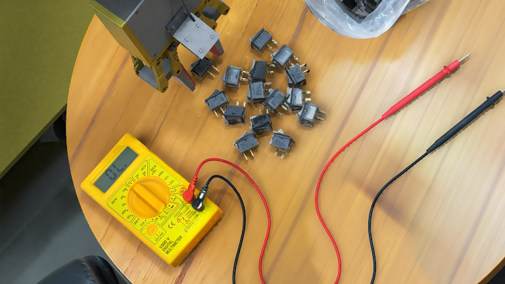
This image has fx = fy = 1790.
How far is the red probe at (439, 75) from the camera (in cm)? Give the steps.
True size ≈ 10.2 cm
Opposite edges: (383, 119), (470, 52)
Size in pixels = √((470 - 383)² + (119 - 52)²) = 110 px
Depth = focal length · true size / size in pixels = 1790 · 10.2 / 110 = 166.0 cm
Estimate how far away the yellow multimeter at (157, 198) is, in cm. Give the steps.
True size ≈ 12.5 cm
Opposite edges: (106, 154), (202, 237)
Size in pixels = √((202 - 106)² + (237 - 154)²) = 127 px
Depth = focal length · true size / size in pixels = 1790 · 12.5 / 127 = 176.2 cm
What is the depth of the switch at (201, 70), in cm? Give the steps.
True size ≈ 2.2 cm
Opposite edges: (195, 76), (212, 62)
Size in pixels = √((212 - 195)² + (76 - 62)²) = 22 px
Depth = focal length · true size / size in pixels = 1790 · 2.2 / 22 = 179.0 cm
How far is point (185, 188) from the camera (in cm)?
167.2
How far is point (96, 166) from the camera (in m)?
1.699
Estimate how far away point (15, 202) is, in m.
2.179
